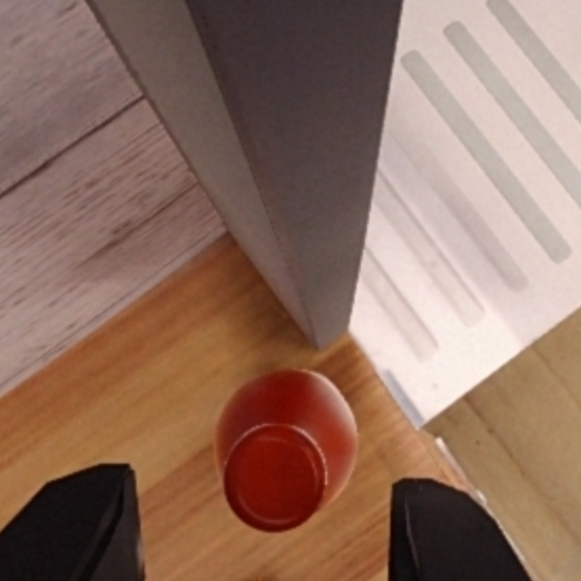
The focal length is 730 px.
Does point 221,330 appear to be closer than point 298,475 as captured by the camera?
No

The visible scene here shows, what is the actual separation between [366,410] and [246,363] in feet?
0.13

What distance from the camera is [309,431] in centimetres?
14.1

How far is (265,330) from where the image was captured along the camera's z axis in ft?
0.75

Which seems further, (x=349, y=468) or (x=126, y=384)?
(x=126, y=384)

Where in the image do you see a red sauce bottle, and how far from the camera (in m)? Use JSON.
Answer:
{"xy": [269, 466], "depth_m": 0.114}

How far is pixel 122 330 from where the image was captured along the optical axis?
0.753 feet

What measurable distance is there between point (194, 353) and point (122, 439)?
1.30 inches

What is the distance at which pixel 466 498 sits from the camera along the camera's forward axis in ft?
0.36

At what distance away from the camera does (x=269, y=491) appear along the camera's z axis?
11.4cm

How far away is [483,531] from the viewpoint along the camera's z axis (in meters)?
0.10

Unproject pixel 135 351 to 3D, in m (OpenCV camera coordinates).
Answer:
(-0.048, 0.018, 0.229)

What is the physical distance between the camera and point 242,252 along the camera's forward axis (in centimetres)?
23.1

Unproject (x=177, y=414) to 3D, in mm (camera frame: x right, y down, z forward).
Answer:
(-34, 37, 226)

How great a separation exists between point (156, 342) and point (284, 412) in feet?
0.31

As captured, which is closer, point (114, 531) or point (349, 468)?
point (114, 531)

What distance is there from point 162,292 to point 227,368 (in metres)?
0.03

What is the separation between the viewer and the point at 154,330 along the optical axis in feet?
0.75
